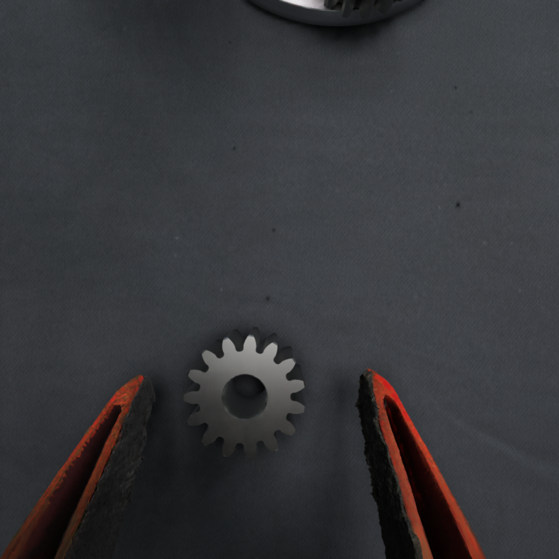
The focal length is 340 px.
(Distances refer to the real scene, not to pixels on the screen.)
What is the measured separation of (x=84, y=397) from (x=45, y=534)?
0.07 meters

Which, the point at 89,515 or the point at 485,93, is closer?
the point at 89,515

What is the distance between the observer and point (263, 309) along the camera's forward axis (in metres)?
0.14

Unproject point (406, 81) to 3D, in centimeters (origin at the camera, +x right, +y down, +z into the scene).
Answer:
(5.5, -8.5, 14.5)

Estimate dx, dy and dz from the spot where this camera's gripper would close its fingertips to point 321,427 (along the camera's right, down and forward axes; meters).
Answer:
(0.026, 0.030, 0.026)

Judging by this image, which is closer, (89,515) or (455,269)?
(89,515)

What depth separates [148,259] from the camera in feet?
0.47

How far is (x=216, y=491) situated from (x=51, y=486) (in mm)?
76

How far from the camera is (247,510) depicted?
139mm

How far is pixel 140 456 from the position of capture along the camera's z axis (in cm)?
10.2

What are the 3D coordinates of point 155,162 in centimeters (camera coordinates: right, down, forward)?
(-5.3, -5.0, 14.3)

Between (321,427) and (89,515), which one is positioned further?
(321,427)

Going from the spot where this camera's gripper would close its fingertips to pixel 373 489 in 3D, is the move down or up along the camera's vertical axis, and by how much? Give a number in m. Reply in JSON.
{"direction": "down", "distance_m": 0.027}

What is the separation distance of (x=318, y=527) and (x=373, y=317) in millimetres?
89

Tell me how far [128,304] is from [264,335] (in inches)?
2.31

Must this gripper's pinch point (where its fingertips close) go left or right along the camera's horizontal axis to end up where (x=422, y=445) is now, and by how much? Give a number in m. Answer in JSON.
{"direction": "right", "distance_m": 0.046}

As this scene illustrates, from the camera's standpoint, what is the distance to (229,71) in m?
0.14

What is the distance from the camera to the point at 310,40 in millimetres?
145

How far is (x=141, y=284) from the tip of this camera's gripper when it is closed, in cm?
6.4

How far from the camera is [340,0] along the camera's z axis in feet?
0.44

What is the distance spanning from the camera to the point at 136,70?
14.4 cm

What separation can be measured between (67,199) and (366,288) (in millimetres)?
131

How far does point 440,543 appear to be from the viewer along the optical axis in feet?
0.26

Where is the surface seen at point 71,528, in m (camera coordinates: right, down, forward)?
(-0.046, 0.055, 0.074)

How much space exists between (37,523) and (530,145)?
0.21 metres
